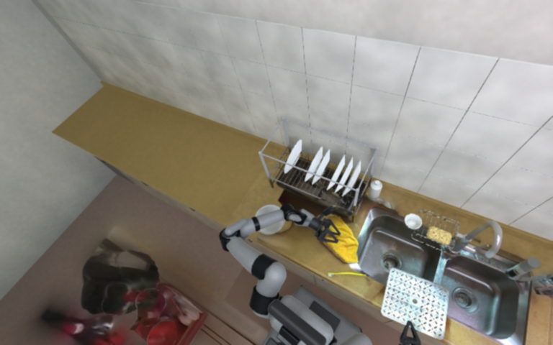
- more distant: the metallic sink tap at [491, 251] or the white sink grid at [400, 301]: the white sink grid
- which nearer pixel [439, 297] or pixel [137, 55]: pixel [439, 297]
- pixel [230, 79]/pixel [335, 310] farther from lens: pixel [335, 310]
- the white plate at [292, 157] distance from lens: 4.5 ft
- pixel [338, 296]-the metal dish rack at [354, 208] closer to camera: the metal dish rack at [354, 208]
- depth of pixel [500, 109]: 2.7 ft
- depth of pixel [365, 145]: 4.1 ft
